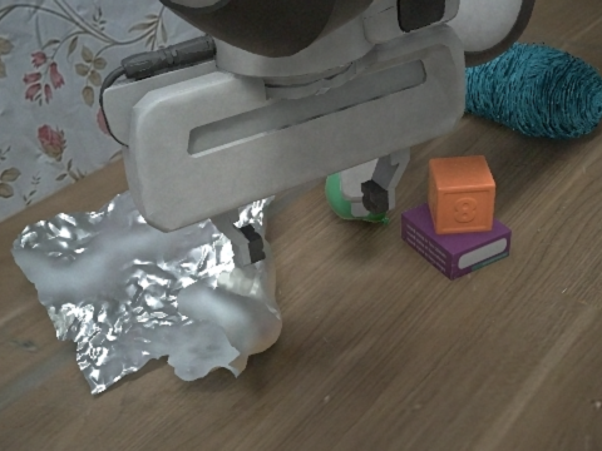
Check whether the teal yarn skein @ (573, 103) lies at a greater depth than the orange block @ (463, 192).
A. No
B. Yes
B

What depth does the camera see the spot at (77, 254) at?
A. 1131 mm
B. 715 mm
B

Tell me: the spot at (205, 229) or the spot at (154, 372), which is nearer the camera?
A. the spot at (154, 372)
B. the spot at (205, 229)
A

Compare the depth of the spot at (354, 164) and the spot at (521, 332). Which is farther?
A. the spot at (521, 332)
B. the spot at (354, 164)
A

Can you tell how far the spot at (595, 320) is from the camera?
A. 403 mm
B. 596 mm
B

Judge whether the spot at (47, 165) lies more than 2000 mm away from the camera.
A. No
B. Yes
A

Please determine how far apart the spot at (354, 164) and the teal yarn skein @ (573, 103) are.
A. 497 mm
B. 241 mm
A

